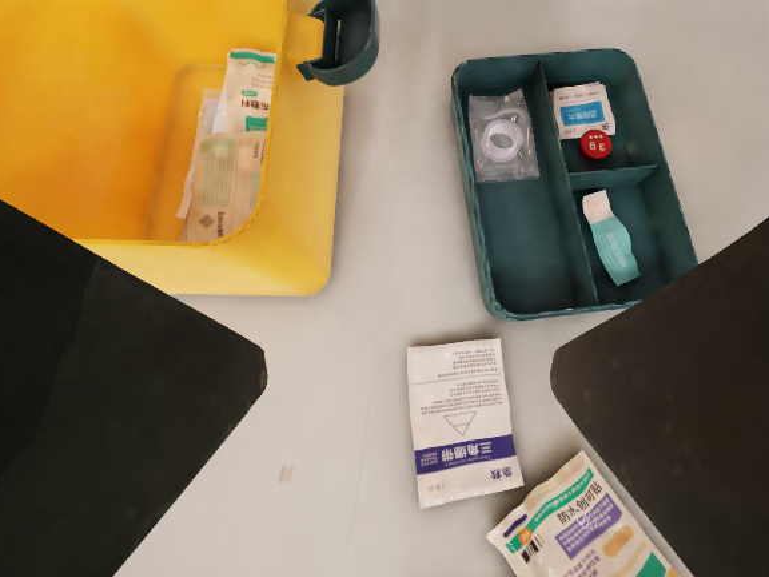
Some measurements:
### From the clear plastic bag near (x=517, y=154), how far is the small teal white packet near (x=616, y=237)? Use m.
Taking depth into account, the clear plastic bag near (x=517, y=154) and the small teal white packet near (x=616, y=237) are 0.102 meters apart.

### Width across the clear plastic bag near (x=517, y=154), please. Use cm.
Width-wise, the clear plastic bag near (x=517, y=154) comes in at 5.1 centimeters.

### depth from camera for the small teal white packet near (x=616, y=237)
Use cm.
In camera coordinates, the small teal white packet near (x=616, y=237) has a depth of 25.1 centimeters.

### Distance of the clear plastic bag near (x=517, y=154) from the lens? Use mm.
The clear plastic bag near (x=517, y=154) has a depth from the camera of 259 millimeters.

